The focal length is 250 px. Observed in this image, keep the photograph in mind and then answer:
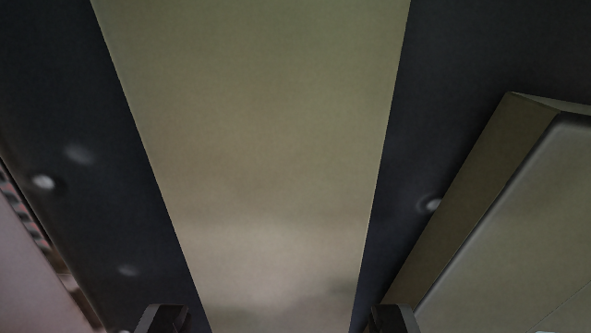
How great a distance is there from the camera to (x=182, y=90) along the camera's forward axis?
65 mm

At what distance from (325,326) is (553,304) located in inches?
4.32

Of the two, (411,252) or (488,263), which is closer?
(488,263)

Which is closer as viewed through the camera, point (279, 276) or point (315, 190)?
point (315, 190)

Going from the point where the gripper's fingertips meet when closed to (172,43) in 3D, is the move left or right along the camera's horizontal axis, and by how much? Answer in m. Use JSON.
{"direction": "left", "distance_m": 0.022}

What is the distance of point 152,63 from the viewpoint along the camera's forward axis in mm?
62

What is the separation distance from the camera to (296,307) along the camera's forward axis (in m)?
0.119

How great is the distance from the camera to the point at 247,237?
94 mm

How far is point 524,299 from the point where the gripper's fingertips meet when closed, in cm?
11.4

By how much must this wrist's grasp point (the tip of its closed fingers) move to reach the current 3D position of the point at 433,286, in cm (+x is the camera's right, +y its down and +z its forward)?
(6.8, -0.9, 0.2)

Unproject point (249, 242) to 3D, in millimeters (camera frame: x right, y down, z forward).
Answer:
(-17, 29, 95)

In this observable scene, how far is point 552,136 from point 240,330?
0.491ft

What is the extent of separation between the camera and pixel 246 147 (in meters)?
0.074

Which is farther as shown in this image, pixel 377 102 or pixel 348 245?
pixel 348 245

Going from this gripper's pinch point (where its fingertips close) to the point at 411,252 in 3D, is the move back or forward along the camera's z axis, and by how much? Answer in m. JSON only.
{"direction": "forward", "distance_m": 0.020}

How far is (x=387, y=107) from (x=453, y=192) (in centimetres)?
6.2

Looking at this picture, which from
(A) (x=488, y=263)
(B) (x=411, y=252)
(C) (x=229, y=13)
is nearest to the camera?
(C) (x=229, y=13)

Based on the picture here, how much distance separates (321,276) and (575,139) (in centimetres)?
9.5

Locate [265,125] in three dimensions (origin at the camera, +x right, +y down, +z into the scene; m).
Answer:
(-0.008, -0.012, 0.071)

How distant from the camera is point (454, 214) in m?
0.103

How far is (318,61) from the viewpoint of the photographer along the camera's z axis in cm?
6.2

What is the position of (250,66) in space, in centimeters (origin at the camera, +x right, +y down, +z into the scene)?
(-1.1, -2.5, 6.2)

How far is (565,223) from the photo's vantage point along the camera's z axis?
0.303 ft

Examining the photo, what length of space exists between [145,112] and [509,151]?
0.113 meters

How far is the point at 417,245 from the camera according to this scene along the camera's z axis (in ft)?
0.410

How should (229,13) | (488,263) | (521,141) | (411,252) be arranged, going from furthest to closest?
(411,252) → (488,263) → (521,141) → (229,13)
